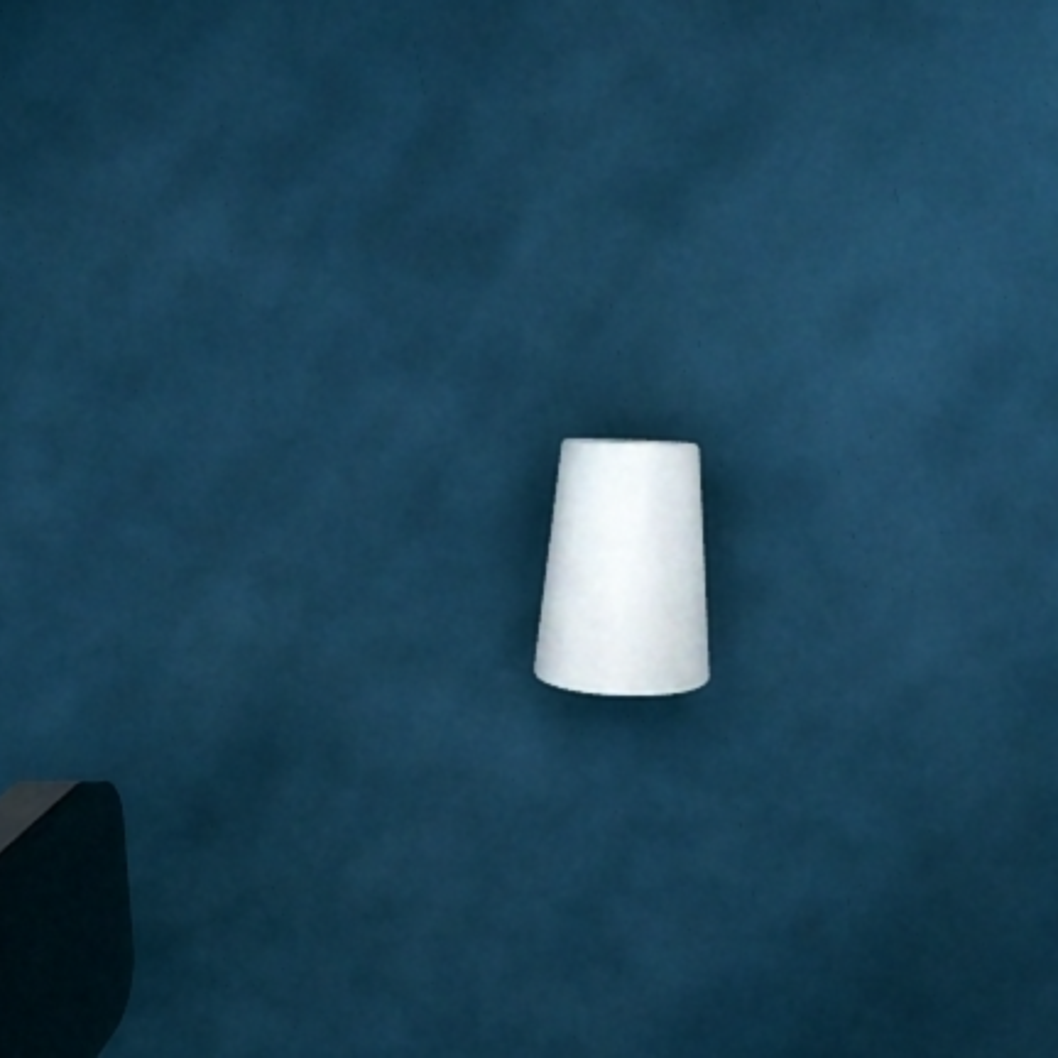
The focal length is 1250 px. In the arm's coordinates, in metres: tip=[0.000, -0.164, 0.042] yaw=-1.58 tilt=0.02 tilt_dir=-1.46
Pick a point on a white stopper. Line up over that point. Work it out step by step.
White stopper: pixel (652, 586)
Where the gripper would land: (613, 708)
Offset right in the picture ≈ 0.004 m
Offset up in the picture ≈ 0.019 m
Picture right, in the arm's axes = (cos(yaw), sin(yaw)) = (cos(-1.58), sin(-1.58)) = (-0.009, -1.000)
Picture up, in the arm's axes = (-sin(yaw), cos(yaw)) = (1.000, -0.009)
Move = offset right × picture right + offset up × picture up = 0.004 × (-0.009, -1.000) + 0.019 × (1.000, -0.009) = (0.019, -0.004) m
Goal = tip + move = (0.000, -0.164) + (0.019, -0.004) = (0.019, -0.168) m
Length of the move = √(0.019² + (-0.004)²) = 0.019 m
Already lined up (within 0.02 m)? 0.019 < 0.02, so yes
